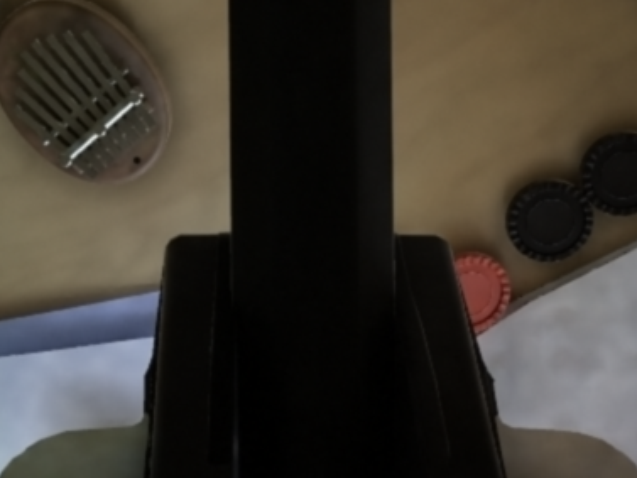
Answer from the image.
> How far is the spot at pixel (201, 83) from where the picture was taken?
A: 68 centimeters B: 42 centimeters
B: 42 centimeters
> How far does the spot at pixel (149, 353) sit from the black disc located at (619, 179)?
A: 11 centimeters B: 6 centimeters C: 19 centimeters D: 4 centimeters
C: 19 centimeters
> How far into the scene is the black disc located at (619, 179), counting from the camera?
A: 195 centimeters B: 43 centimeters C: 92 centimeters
B: 43 centimeters
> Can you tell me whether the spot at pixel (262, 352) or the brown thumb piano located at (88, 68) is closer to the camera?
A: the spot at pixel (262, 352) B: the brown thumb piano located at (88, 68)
A: the spot at pixel (262, 352)
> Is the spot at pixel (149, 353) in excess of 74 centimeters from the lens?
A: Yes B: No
B: No
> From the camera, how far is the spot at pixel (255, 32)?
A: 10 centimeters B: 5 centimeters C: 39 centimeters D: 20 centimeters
A: 10 centimeters
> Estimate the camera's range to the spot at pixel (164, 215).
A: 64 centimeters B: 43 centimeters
B: 43 centimeters
